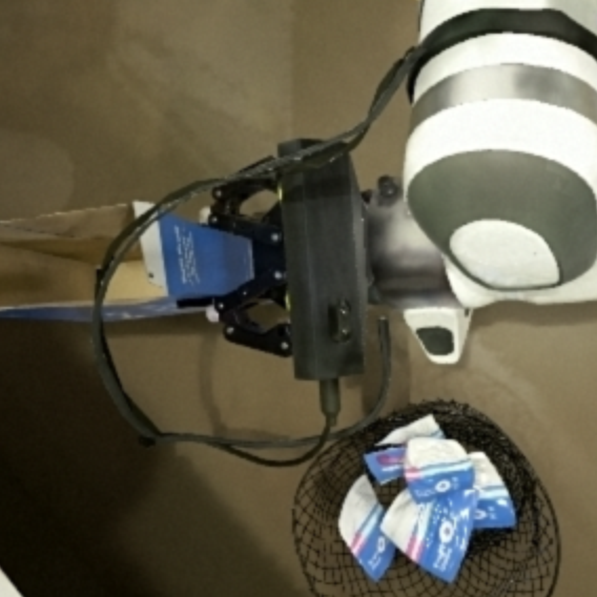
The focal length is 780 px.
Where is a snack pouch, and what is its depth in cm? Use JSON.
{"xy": [448, 465], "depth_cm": 62.6}
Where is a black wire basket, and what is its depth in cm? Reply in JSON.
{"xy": [450, 434], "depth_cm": 66.9}
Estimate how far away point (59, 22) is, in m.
0.782
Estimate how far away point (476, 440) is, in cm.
66.4
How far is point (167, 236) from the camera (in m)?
0.479
